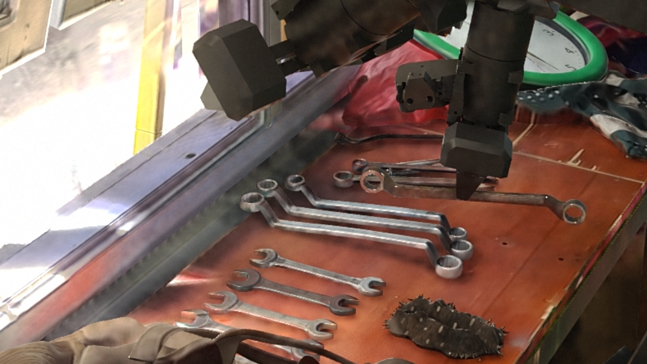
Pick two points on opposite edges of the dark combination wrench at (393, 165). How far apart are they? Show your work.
Actual size ≈ 9.7 cm
Edges: (351, 165), (441, 165)
Size in the image = 441 - 351 = 90 px
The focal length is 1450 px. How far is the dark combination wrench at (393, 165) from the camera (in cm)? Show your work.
Depth = focal length * actual size / size in the image = 1450 * 9.7 / 90 = 156.3 cm
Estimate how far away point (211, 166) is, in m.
1.419
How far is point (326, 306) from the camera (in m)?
1.306
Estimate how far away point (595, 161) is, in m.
1.600
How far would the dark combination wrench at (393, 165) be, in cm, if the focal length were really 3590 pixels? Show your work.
Depth = focal length * actual size / size in the image = 3590 * 9.7 / 90 = 386.9 cm
